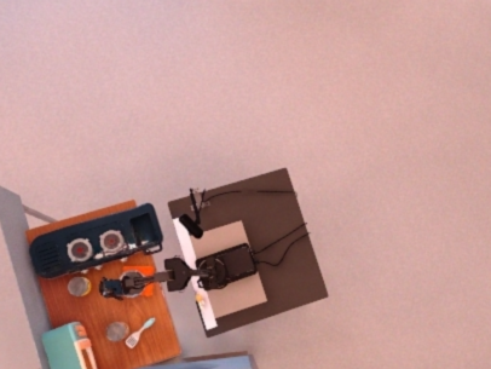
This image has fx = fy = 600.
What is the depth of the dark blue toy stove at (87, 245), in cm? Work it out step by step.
Real size ≈ 45.0 cm
Edge pixels: (32, 262), (159, 225)
Size in the image = √((159 − 32)² + (262 − 225)²) = 132 px
Distance from the camera = focal length × real size / size in the image = 600 × 45.0 / 132 = 204.5 cm
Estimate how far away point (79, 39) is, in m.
2.995
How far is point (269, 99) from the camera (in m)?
3.106
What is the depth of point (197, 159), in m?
3.008
